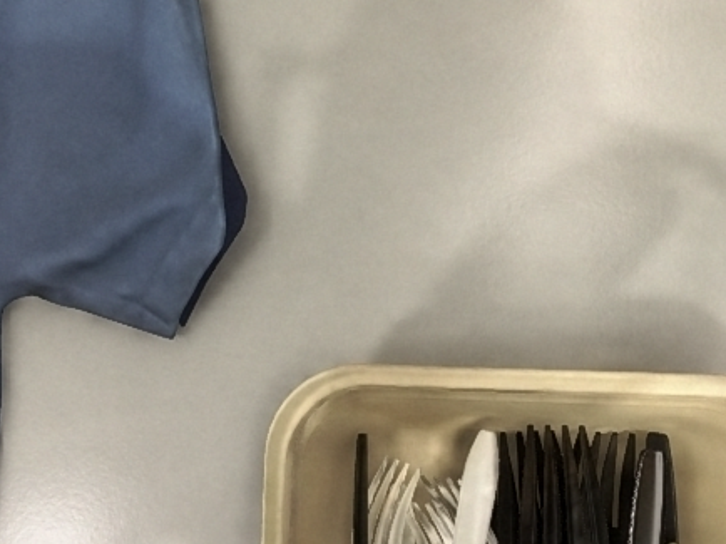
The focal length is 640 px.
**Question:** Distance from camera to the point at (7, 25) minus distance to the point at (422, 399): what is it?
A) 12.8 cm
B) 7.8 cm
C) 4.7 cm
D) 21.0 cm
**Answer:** C)

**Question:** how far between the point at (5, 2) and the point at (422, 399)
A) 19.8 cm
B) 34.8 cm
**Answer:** A)

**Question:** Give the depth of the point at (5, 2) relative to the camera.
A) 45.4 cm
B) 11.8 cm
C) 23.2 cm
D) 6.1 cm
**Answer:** C)

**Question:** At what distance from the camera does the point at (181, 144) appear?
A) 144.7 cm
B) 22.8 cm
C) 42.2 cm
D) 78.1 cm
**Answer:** B)

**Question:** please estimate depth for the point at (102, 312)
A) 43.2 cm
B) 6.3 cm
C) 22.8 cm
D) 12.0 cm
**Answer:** C)

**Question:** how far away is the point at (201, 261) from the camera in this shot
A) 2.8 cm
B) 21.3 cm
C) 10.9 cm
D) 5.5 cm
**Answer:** B)

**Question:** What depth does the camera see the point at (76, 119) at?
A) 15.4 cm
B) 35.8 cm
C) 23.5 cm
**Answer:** C)

